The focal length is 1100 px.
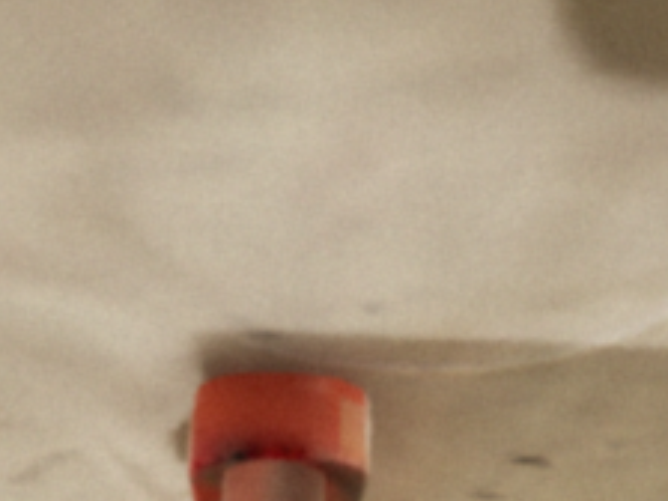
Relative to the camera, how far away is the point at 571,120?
7.6 cm

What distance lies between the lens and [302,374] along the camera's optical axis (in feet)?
0.357

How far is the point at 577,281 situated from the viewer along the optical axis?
95 mm

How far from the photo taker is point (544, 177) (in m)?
0.082

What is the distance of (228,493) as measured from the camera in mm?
105

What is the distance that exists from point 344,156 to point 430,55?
1.2 cm

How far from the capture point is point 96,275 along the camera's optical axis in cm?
9.5

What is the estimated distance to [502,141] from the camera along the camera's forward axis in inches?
3.09

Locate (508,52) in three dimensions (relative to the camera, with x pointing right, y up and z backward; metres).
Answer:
(0.011, 0.012, -0.071)

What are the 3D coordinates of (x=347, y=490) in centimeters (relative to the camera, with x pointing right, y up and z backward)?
(0.1, -2.5, -11.2)

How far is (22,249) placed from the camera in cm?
9.1

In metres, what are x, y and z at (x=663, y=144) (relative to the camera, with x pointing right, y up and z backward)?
(0.023, 0.007, -0.079)

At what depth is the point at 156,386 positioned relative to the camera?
0.115 m
